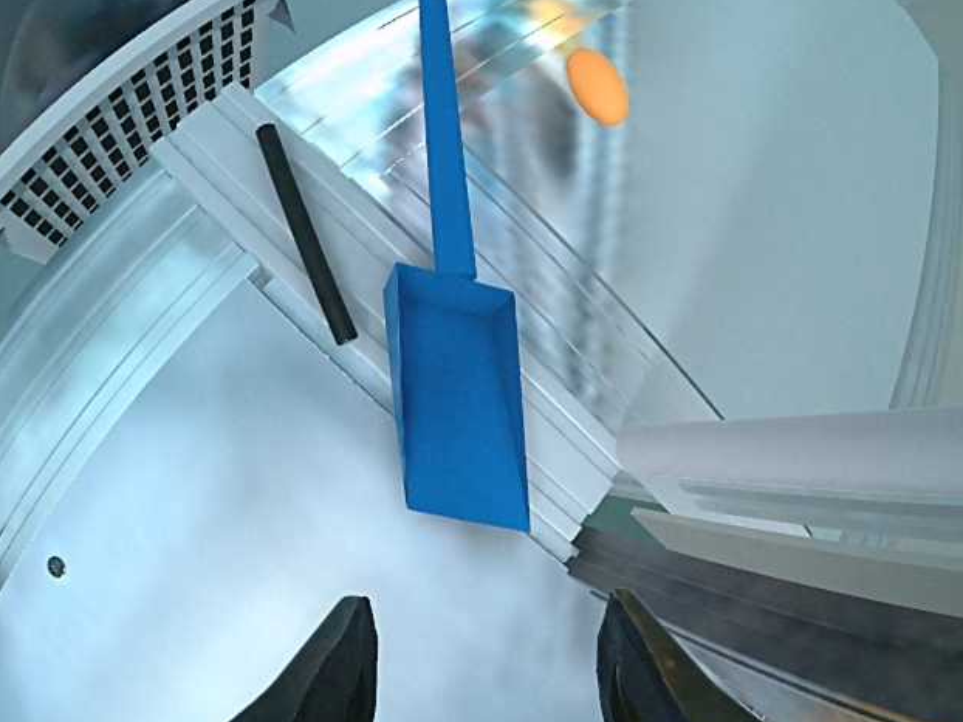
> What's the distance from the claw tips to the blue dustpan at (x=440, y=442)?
14 cm
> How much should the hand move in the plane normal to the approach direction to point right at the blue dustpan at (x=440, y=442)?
left by 2 cm / down by 4 cm
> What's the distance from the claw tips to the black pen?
18 cm
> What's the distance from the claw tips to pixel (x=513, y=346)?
15 cm
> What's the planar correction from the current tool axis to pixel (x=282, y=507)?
left by 9 cm / down by 6 cm
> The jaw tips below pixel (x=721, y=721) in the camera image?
no
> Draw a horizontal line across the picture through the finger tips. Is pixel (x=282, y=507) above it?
yes
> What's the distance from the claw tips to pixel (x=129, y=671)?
21 cm
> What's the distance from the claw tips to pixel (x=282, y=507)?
15 cm
